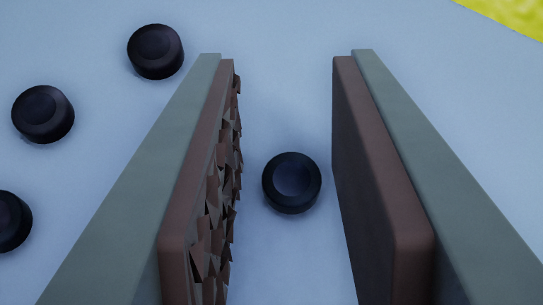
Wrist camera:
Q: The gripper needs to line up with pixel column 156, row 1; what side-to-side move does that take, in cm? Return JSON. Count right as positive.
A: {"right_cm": -2.8}
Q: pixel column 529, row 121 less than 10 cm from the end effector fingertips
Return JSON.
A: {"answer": true}
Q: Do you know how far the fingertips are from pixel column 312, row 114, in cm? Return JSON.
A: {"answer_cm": 1.9}
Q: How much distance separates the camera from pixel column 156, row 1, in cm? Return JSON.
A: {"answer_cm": 12.6}
